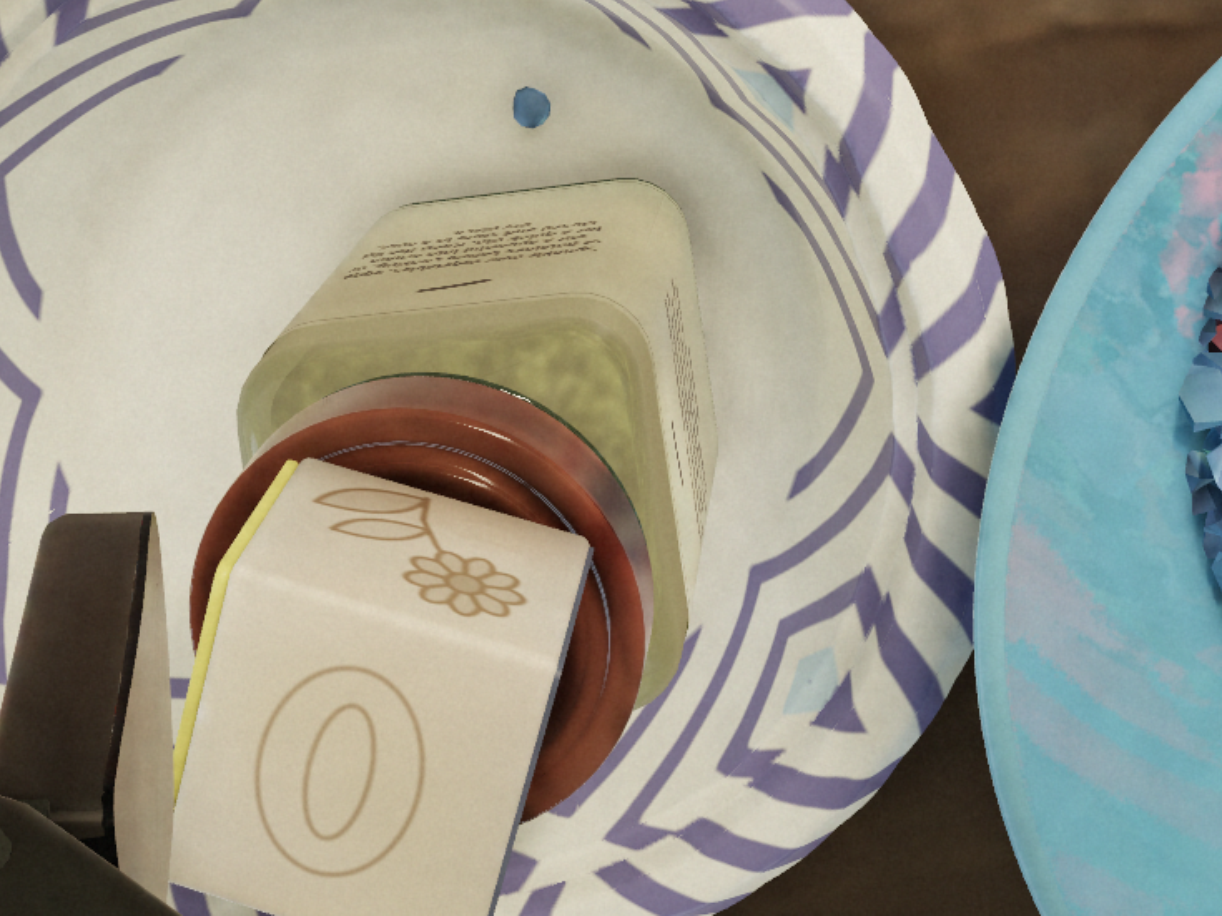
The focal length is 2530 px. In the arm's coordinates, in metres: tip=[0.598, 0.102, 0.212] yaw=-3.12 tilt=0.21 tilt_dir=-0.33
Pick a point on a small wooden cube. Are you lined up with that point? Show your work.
Small wooden cube: at (364, 773)
Where the gripper would land: (801, 152)
Offset right in the image ~ -0.034 m
Offset up in the image ~ -0.030 m
Image right, in the arm's axes = (cos(yaw), sin(yaw)) = (cos(-3.12), sin(-3.12)) = (-1.000, -0.022)
Image up, in the arm's axes = (-sin(yaw), cos(yaw)) = (0.022, -1.000)
Move = offset right * image right + offset up * image up = -0.034 * (-1.000, -0.022) + (-0.030) * (0.022, -1.000) = (0.033, 0.031) m
Goal = tip + move = (0.598, 0.102) + (0.033, 0.031) = (0.631, 0.133) m
Length of the move = sqrt(0.033**2 + 0.031**2) = 0.045 m
Lined up (within 0.02 m)? 0.045 >= 0.02, so no
